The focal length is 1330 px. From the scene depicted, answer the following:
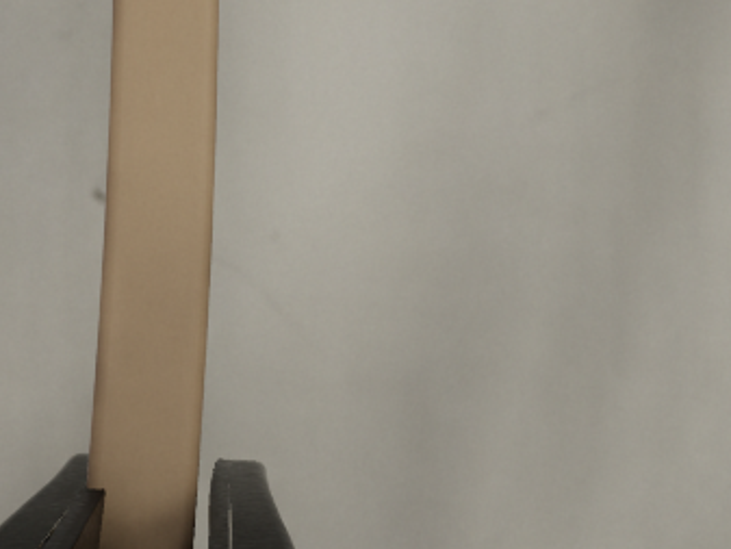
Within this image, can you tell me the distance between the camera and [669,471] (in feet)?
0.728

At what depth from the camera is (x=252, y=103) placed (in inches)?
8.55

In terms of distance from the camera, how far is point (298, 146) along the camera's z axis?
0.218 m

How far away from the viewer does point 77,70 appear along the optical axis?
0.699 ft

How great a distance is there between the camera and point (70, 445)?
0.677 ft

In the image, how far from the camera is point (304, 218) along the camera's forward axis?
21.6cm

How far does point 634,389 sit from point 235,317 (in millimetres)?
67

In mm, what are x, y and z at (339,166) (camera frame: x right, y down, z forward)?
(-4, -18, 218)

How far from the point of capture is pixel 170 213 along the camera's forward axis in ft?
0.439

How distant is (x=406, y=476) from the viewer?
215mm

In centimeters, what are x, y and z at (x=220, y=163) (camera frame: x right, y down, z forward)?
(-2.4, -1.8, 21.5)

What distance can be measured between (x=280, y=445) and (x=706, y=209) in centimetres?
8.2

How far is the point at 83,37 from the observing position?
0.701 ft

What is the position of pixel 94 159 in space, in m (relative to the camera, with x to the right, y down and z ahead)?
(-0.043, -0.018, 0.212)

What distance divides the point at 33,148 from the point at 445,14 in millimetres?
71
